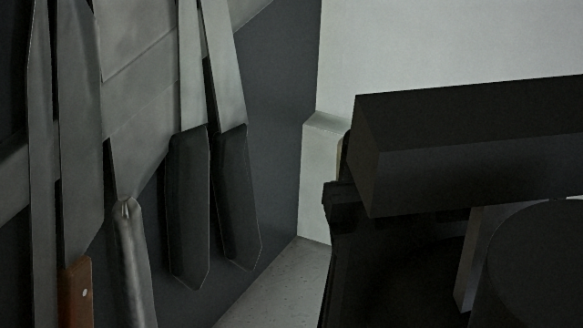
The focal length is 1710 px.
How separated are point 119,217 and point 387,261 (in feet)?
1.538

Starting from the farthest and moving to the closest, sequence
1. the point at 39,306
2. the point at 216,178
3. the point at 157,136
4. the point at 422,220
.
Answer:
the point at 216,178
the point at 157,136
the point at 39,306
the point at 422,220

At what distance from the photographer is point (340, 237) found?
532 mm

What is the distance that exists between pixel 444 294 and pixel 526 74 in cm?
67.8

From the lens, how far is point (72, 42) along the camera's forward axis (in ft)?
2.936

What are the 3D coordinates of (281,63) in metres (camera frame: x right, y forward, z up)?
(-0.007, 1.196, 0.071)

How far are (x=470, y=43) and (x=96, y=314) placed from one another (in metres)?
0.342

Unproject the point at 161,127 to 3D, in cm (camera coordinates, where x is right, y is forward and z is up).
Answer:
(-7.8, 102.4, 2.2)

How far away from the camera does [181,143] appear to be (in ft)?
3.423

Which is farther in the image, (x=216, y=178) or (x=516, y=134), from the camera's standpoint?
(x=216, y=178)

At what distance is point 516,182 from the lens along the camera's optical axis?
48.8 centimetres

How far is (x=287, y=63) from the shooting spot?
120.5cm

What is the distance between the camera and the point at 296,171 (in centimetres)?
127.8

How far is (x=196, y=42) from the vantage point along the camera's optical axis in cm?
103.1

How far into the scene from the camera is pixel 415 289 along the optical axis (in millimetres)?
535

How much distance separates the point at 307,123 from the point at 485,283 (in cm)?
82.2

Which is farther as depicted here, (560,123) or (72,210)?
(72,210)

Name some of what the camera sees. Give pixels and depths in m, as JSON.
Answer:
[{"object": "long knife", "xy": [40, 308], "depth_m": 0.941}, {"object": "cleaver", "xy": [127, 146], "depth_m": 0.989}]
